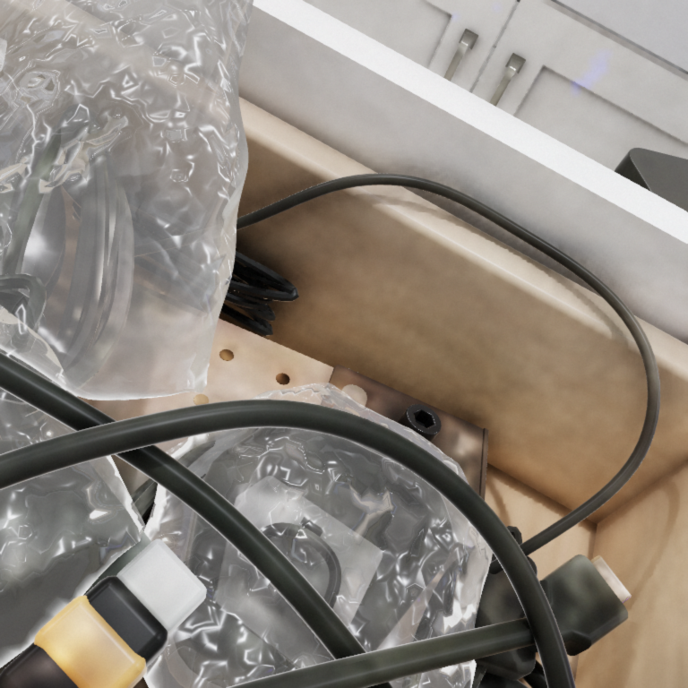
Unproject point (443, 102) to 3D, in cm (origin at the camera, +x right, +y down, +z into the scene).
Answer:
(3.0, -7.3, 20.8)

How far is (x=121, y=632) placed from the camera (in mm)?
135

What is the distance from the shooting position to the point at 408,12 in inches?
33.03

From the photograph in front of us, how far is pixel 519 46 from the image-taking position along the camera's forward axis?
807mm

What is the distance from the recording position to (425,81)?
0.212 meters

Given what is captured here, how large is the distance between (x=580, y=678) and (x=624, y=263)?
13.5cm

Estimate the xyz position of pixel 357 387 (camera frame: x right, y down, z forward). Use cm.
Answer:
(0.5, 1.6, 24.6)

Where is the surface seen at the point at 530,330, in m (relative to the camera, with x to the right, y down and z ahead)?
(0.061, -0.004, 0.224)

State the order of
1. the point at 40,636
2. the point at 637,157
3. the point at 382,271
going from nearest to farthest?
the point at 40,636 → the point at 382,271 → the point at 637,157

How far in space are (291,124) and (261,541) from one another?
0.448 ft

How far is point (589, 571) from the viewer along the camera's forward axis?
7.84 inches

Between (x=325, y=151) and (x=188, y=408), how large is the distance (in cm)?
10.9

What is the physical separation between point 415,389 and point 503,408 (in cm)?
3.3

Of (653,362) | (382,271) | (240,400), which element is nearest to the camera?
(240,400)

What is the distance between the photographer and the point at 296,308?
0.846 feet

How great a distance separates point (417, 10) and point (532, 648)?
0.813 metres

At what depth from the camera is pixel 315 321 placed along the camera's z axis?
258 mm

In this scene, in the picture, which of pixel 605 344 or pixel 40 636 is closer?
pixel 40 636

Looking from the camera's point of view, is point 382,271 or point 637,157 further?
point 637,157

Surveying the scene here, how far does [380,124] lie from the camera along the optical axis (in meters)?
0.215

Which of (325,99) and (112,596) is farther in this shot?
(325,99)

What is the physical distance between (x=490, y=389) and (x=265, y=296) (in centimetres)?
8.6

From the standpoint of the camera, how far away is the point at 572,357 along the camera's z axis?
22.4 centimetres
